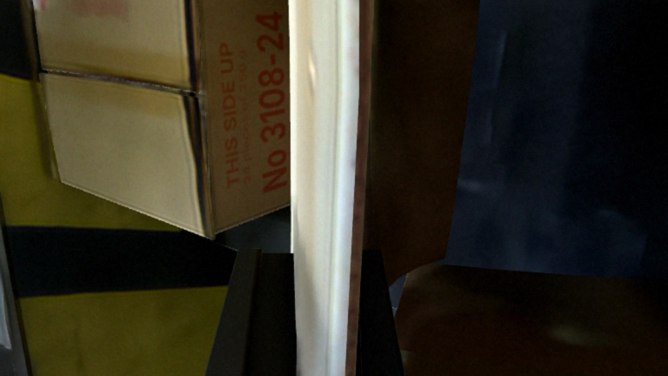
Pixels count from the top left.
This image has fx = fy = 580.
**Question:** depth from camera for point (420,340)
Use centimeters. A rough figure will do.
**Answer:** around 42 centimeters

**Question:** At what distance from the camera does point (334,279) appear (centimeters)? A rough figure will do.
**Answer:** around 7 centimeters

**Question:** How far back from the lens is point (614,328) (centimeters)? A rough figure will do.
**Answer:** around 43 centimeters

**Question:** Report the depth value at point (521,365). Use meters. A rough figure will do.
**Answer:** around 0.39 meters

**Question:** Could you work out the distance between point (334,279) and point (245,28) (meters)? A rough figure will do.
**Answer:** around 0.53 meters

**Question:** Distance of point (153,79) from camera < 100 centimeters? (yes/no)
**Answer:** yes

